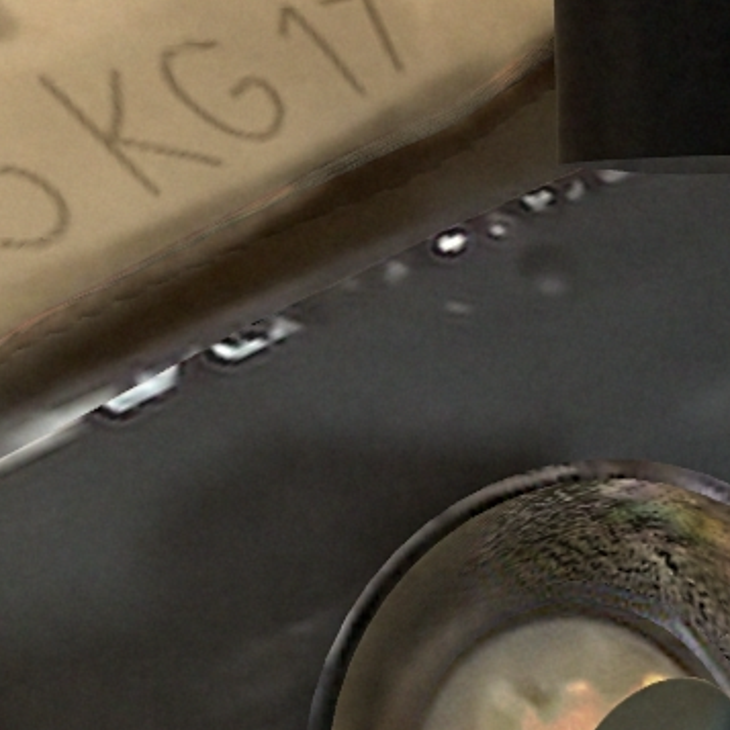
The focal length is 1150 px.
How far off is the spot at pixel column 21, row 385 from whoever took this picture in mm?
=> 273
Let me know the depth of the spot at pixel column 297, row 158. Answer in mm.
=> 265
Compute the depth of the spot at pixel column 706, row 639 in camera coordinates. Answer in mm.
=> 218
How far is the spot at pixel column 21, row 385 to the spot at pixel column 297, row 158 in mm?
=> 81
Give the depth of the spot at pixel column 72, row 354 relative to the camera. Answer in mm.
=> 276
